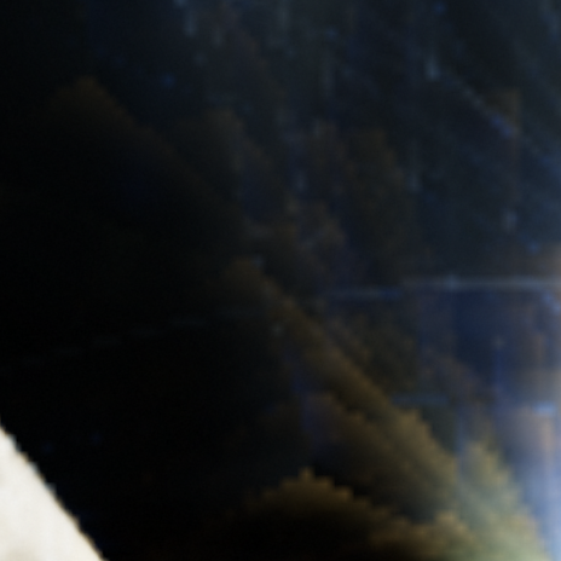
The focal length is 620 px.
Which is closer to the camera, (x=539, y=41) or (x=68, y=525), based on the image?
(x=539, y=41)

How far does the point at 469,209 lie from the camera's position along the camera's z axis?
0.454 metres

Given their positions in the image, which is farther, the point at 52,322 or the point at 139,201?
the point at 52,322

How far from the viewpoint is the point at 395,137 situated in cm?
39.6

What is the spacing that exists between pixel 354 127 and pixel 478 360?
1.038 feet

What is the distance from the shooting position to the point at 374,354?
1.850 ft

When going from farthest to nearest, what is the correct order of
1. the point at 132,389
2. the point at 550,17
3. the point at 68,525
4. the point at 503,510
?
the point at 503,510
the point at 68,525
the point at 132,389
the point at 550,17

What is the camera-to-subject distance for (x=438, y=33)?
34.8 cm

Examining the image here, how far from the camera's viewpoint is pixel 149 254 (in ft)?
1.424

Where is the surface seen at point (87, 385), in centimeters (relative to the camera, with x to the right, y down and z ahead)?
(-15.4, 8.3, 52.3)

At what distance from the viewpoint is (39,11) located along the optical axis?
31.0cm

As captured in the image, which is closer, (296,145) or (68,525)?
(296,145)

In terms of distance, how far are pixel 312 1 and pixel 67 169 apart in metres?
0.173

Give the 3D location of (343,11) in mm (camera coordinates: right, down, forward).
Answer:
(35, -148, 331)

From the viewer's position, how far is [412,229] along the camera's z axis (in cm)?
45.8

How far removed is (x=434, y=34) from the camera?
34.8 centimetres

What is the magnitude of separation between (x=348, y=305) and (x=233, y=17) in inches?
10.10

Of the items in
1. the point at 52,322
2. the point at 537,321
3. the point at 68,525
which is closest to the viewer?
the point at 52,322

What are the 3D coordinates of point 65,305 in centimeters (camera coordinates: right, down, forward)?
(-15.0, 1.6, 45.5)

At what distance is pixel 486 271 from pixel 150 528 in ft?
1.555

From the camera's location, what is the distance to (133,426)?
57.6cm

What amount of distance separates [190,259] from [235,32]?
16.8cm

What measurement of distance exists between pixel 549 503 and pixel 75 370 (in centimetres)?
73.8
